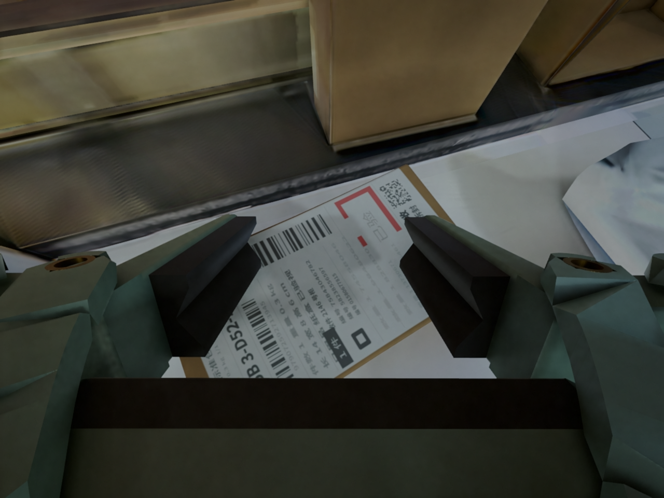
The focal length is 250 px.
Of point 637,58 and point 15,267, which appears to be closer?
point 15,267

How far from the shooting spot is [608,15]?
0.24m

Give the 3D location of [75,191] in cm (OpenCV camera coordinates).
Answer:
(-24.5, -5.5, 23.6)

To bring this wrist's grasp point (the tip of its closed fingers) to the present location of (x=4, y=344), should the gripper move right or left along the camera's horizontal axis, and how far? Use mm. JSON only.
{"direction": "left", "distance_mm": 31}

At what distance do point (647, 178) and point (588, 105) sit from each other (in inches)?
6.66

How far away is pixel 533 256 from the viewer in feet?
0.85

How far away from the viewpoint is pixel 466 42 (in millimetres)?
197

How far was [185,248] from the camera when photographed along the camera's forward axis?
6.2 centimetres

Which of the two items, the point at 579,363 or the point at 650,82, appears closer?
the point at 579,363

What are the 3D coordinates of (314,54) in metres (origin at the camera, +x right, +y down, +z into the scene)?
(-0.015, -0.173, 0.220)

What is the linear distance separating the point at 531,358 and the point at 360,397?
39mm

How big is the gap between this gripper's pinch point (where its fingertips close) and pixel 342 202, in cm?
3.5

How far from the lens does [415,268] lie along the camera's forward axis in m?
0.09

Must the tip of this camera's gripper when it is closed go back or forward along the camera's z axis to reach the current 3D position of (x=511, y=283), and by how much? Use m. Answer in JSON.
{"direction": "back", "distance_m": 0.055}

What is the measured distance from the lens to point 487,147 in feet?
1.02

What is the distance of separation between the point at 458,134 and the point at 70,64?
37.9 cm

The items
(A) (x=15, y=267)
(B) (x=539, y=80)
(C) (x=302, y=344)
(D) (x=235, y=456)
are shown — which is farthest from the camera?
(B) (x=539, y=80)

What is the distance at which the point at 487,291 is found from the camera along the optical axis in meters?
0.05

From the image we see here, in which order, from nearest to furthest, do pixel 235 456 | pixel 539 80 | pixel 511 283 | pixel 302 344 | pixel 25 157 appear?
pixel 235 456 → pixel 511 283 → pixel 302 344 → pixel 25 157 → pixel 539 80

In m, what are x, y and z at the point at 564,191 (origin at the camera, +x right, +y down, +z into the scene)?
(0.272, -0.068, 0.289)

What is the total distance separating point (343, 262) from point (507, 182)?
0.28 metres

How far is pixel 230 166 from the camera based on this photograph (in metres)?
0.25

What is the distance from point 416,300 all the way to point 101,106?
1.184ft

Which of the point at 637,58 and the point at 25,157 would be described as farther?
the point at 637,58

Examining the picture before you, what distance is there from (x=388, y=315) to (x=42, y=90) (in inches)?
14.47

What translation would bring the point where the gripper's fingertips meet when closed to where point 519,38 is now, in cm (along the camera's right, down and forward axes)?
(15.8, -17.2, 10.3)

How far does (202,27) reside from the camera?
0.23 metres
